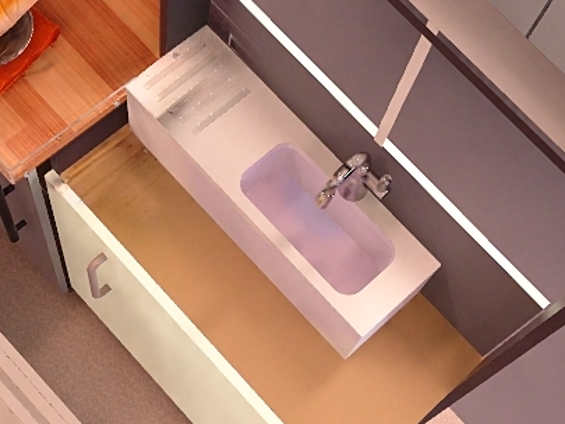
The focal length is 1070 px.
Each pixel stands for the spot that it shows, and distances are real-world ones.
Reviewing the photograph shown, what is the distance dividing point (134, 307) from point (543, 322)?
21.39 inches

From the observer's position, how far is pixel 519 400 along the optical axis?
61.38 inches

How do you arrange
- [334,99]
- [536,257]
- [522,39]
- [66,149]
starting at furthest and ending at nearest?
1. [536,257]
2. [66,149]
3. [334,99]
4. [522,39]

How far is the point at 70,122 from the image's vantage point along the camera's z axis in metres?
1.08

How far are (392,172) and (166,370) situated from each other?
484 mm

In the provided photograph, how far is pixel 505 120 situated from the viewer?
5.652ft

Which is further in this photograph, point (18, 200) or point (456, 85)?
point (456, 85)

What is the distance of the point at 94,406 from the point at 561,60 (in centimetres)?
85.3

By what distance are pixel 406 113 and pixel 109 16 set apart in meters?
0.70

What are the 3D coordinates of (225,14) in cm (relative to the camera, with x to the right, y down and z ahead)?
(-5.7, -19.6, 106.6)

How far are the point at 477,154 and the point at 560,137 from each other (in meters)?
0.95

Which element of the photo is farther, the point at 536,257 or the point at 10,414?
the point at 536,257

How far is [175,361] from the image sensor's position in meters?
1.25

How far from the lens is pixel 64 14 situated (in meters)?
1.12

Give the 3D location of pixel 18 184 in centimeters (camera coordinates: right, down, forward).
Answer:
(-29.0, -3.0, 117.6)

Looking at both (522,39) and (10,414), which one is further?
(10,414)

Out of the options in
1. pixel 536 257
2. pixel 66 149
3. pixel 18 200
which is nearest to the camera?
pixel 66 149

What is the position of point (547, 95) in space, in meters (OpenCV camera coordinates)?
(0.182, -0.080, 0.735)

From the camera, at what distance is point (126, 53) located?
3.643ft

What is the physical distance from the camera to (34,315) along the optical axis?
152.2cm

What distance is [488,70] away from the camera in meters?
0.77

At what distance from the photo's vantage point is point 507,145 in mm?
1707

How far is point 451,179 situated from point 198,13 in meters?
0.71
